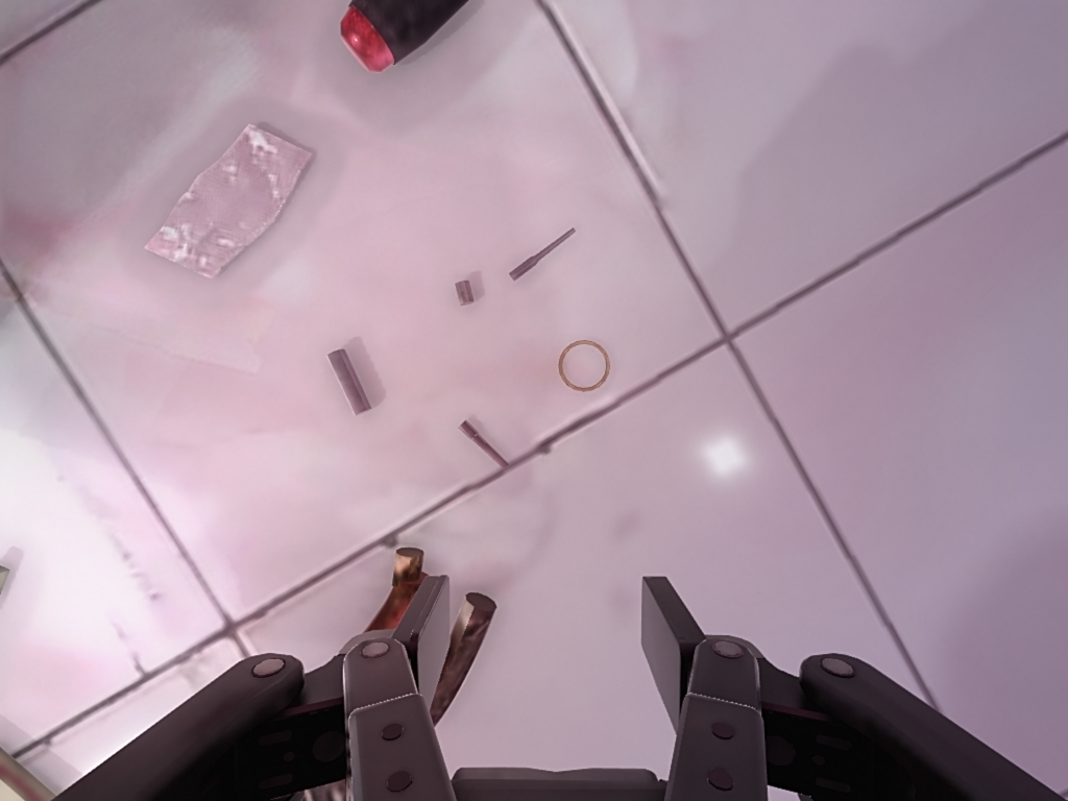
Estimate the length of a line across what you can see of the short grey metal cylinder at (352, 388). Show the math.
Actual span ≈ 3.3 cm
Opposite edges: (334, 350), (364, 412)
Apparent span = sqrt((364 - 334)^2 + (412 - 350)^2) = 69 px
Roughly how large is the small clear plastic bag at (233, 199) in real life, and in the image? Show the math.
Actual span ≈ 7.8 cm
Opposite edges: (185, 266), (279, 138)
Apparent span = sqrt((279 - 185)^2 + (266 - 138)^2) = 159 px
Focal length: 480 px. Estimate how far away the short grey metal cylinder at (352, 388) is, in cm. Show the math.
Depth = focal length * actual span / apparent span = 480 * 3.3 / 69 = 23.0 cm
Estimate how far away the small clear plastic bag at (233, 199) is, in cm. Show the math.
Depth = focal length * actual span / apparent span = 480 * 7.8 / 159 = 23.5 cm
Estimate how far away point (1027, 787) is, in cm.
6.4
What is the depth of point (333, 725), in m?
0.09
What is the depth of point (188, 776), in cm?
7.0
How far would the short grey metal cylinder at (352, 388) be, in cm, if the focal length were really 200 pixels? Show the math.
Depth = focal length * actual span / apparent span = 200 * 3.3 / 69 = 9.6 cm
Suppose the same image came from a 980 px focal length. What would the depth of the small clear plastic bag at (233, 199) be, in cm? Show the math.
Depth = focal length * actual span / apparent span = 980 * 7.8 / 159 = 48.1 cm
